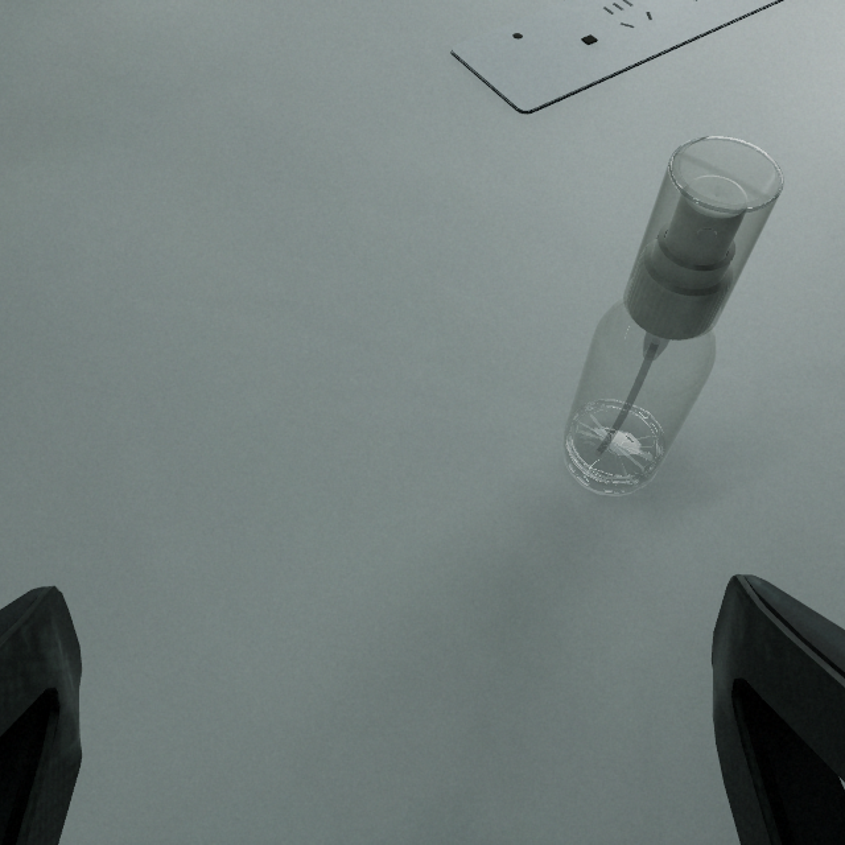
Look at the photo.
How much jaw opening does the clear bottle cover at (666, 287) require in cm? A rough figure will do.

2 centimetres.

What's the overall length of the clear bottle cover at (666, 287) in cm? A rough figure will do.

5 centimetres.

How far off is the clear pump bottle at (627, 428) from whoever took this picture in cm? A rough figure will do.

22 centimetres.

Checking: how far is the clear bottle cover at (666, 287) from my camera right now in cm? A rough figure will do.

18 centimetres.

